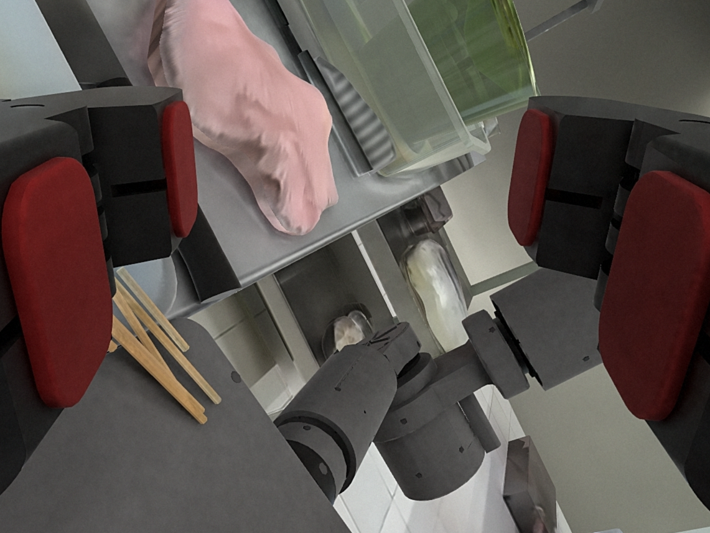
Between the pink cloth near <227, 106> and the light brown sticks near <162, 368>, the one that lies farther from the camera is the pink cloth.
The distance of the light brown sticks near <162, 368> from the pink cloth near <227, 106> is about eighteen centimetres.
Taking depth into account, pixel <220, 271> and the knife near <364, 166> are thirty-one centimetres apart.
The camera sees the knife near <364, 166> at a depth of fifty-four centimetres.
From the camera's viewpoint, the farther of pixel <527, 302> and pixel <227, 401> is pixel <527, 302>.
